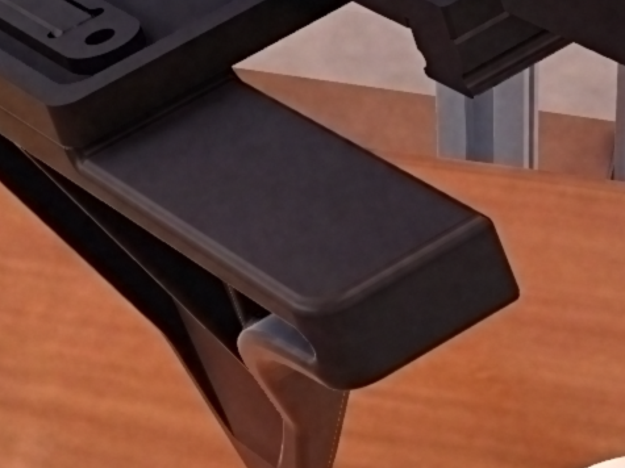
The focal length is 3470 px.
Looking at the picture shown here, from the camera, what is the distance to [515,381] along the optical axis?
0.530 metres

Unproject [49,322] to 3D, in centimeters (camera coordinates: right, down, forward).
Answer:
(-4.1, 1.4, 54.1)

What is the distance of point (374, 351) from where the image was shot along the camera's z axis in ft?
1.065

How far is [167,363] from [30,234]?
0.034m

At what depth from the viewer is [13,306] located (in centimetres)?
54.3

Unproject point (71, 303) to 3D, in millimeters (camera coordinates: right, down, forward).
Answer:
(-38, 11, 543)

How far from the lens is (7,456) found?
1.724 feet

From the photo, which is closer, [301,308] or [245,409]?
[301,308]

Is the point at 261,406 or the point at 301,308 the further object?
the point at 261,406

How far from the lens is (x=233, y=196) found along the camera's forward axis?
13.57 inches

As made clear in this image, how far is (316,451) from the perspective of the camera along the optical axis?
0.413m

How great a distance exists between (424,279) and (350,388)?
0.041 ft

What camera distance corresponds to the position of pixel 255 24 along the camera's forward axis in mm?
367

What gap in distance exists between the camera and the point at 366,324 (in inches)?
12.73

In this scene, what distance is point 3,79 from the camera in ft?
1.213

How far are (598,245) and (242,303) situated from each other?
19.2 centimetres

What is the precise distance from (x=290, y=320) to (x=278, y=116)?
0.037 m

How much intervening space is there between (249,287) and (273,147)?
0.024 metres

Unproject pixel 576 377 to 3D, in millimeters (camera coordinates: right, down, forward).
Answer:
(40, 22, 530)
